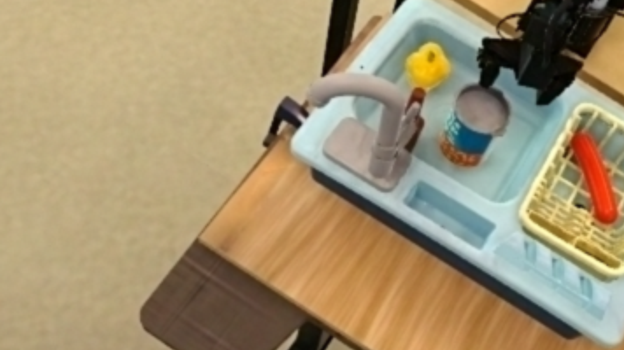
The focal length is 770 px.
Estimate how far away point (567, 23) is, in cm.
65.8
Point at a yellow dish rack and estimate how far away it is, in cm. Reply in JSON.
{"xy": [591, 265], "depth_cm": 78.8}
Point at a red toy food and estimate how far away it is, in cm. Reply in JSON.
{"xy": [605, 205], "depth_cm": 85.6}
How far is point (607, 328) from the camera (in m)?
0.764
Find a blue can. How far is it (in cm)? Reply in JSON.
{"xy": [460, 144], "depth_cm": 85.1}
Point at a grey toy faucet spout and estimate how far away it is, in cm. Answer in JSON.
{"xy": [365, 84], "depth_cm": 65.5}
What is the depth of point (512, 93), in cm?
94.4
